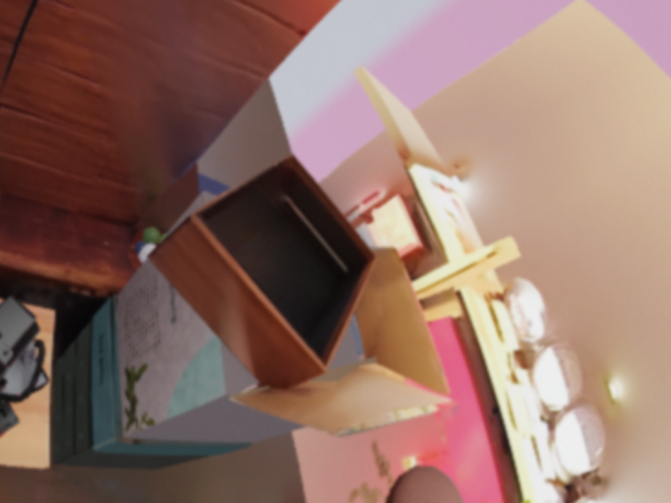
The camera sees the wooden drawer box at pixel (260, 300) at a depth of 46.9 centimetres.
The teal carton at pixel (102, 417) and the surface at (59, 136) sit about 56.7 centimetres from each other.
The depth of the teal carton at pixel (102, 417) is 68.0 centimetres.
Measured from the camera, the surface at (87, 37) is 51.8 centimetres away.
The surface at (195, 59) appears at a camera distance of 62.7 centimetres.
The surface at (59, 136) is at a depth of 65.1 centimetres.
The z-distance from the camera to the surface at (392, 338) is 80.8 centimetres.
